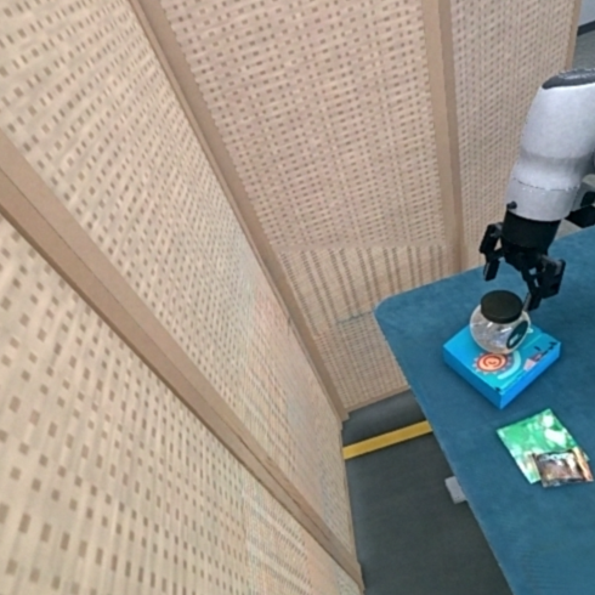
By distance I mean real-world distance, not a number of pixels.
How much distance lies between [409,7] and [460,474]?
0.818 metres

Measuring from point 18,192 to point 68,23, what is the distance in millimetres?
269

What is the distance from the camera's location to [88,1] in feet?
1.703

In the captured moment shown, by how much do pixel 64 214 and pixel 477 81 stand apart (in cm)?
89.4

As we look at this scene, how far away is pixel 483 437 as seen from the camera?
0.703 meters

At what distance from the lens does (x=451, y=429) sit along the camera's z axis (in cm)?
72.9

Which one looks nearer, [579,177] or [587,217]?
[579,177]

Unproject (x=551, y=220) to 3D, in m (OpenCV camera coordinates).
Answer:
(0.350, -0.106, 0.553)

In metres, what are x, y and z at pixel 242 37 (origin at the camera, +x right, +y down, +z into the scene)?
(-0.096, -0.458, 0.718)

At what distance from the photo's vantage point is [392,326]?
924 mm

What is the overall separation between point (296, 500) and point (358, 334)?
59.5cm

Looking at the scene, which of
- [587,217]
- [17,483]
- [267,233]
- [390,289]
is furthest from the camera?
[390,289]

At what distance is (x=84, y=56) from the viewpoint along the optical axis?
1.583ft

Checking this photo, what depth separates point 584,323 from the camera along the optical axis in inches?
31.28

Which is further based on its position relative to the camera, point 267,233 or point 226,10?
point 267,233

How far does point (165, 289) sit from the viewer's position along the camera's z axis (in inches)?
21.08

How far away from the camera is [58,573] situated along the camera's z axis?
0.254 meters
